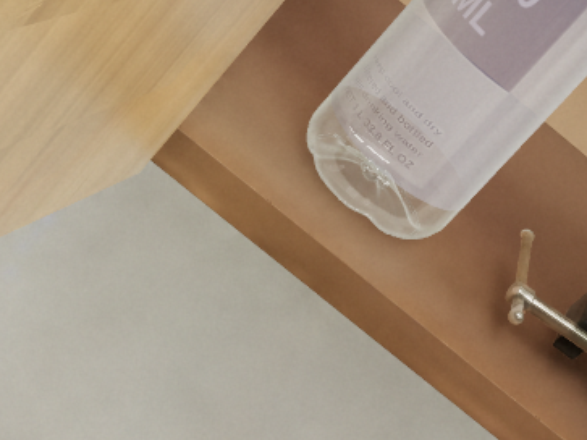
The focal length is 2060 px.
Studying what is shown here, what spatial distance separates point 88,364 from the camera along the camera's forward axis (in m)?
1.205

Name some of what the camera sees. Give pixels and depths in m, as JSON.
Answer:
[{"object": "water bottle", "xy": [430, 112], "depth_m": 0.803}]

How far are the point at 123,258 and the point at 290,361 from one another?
0.369 ft

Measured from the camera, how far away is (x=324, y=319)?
1170mm

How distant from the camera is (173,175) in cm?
79.1

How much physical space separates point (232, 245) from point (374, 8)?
18.3 cm

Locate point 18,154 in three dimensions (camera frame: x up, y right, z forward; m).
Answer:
(0.019, -0.081, 0.606)

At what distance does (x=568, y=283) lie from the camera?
0.940m

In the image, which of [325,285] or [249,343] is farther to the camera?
[249,343]

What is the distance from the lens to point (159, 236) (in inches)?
45.95

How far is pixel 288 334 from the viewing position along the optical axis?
1.177 meters

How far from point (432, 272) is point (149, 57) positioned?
23.7 cm

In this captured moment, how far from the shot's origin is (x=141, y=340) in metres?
1.194

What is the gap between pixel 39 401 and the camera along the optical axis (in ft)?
4.002

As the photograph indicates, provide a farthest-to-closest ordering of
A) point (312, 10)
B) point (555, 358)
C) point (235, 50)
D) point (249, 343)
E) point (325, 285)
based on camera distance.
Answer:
point (249, 343) > point (312, 10) > point (555, 358) > point (325, 285) > point (235, 50)

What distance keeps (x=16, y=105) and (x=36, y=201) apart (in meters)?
0.112

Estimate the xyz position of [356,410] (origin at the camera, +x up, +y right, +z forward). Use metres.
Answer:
(-0.110, 0.036, 1.189)

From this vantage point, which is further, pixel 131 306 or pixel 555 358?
pixel 131 306
